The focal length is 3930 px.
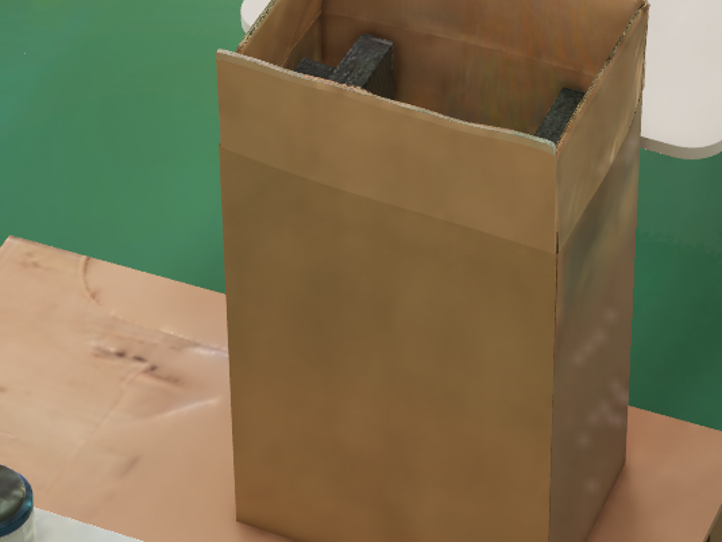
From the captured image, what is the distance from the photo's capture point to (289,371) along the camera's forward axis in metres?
4.398

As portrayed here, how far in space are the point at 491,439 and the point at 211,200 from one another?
3.347 ft

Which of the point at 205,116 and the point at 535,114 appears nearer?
the point at 535,114

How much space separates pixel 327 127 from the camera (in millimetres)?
4126

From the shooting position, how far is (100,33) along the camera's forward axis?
217.11 inches

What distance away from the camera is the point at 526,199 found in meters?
4.070

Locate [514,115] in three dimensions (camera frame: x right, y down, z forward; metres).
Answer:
(0.172, -0.173, 4.388)

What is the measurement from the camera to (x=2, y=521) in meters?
3.442

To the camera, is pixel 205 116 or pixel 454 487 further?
pixel 205 116

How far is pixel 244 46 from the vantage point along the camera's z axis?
13.605ft

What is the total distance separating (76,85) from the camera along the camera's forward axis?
5.428m

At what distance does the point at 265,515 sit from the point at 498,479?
346mm

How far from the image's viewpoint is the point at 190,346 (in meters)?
4.832

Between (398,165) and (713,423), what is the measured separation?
0.939 m

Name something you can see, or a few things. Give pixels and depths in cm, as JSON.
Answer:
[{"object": "large cardboard box", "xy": [408, 271], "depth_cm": 421.1}]

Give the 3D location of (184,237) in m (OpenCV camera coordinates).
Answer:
(-0.233, -0.045, 5.189)

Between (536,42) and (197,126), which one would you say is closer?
(536,42)

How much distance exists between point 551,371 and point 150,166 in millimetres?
1212
